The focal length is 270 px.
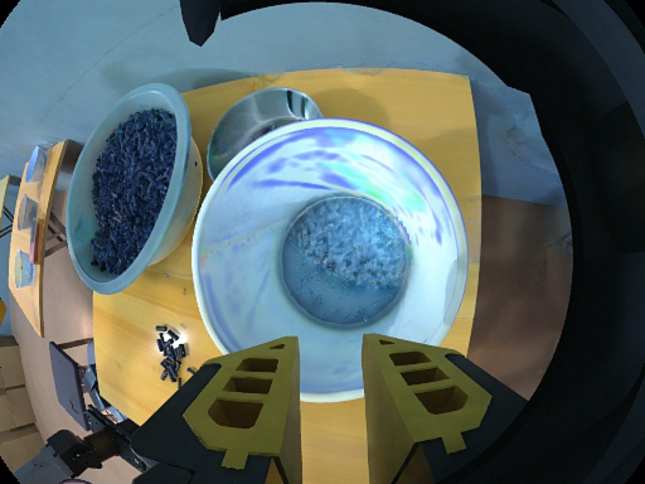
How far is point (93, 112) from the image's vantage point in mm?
390

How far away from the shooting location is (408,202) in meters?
0.182

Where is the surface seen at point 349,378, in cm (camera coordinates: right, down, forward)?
(1.6, 8.3, 14.7)

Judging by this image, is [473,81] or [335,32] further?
[473,81]

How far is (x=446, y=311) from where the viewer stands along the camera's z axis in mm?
125

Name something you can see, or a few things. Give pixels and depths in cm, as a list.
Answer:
- white round container (260, 194): 20.0 cm
- pale teal basin (100, 282): 24.6 cm

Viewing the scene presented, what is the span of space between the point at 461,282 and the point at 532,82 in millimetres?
131

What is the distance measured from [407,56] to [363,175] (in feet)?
0.654

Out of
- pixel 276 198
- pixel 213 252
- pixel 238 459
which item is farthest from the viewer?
pixel 276 198

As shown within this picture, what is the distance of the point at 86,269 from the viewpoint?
10.46 inches

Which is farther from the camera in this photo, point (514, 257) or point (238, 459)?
point (514, 257)

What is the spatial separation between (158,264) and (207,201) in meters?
0.233

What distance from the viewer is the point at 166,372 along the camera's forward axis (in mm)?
309

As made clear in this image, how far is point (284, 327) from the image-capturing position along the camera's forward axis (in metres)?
0.209

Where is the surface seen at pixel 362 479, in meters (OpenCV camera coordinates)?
(0.049, 0.295, 0.237)

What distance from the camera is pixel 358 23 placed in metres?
0.220

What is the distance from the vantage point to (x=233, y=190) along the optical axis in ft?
0.585

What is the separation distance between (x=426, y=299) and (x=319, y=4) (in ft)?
0.960
